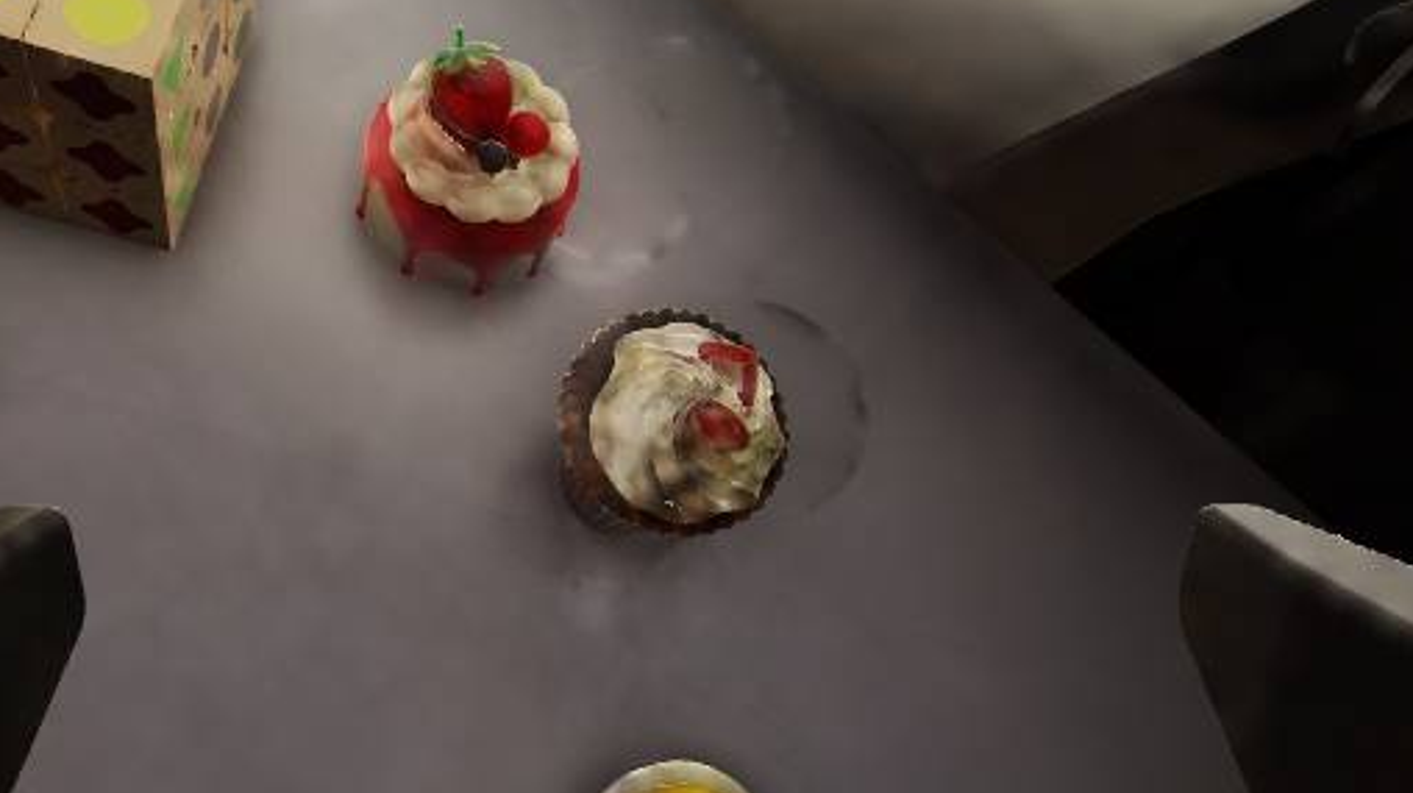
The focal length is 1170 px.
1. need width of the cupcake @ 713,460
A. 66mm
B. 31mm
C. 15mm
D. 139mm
A.
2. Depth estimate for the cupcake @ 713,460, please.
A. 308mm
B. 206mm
A.
